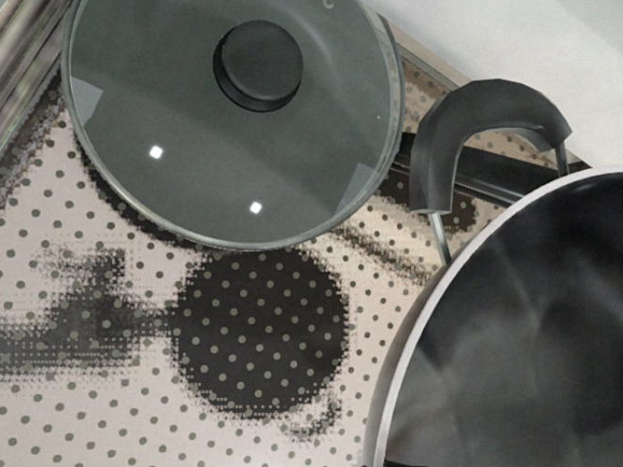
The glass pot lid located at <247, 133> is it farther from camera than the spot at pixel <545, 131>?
Yes
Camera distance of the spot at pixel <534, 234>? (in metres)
0.267 metres
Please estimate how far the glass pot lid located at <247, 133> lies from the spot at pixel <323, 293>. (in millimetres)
155 millimetres
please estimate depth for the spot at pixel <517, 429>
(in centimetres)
27.6 centimetres
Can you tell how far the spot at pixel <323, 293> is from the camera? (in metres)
0.497 metres
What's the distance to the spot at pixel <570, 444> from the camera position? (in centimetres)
28.6 centimetres
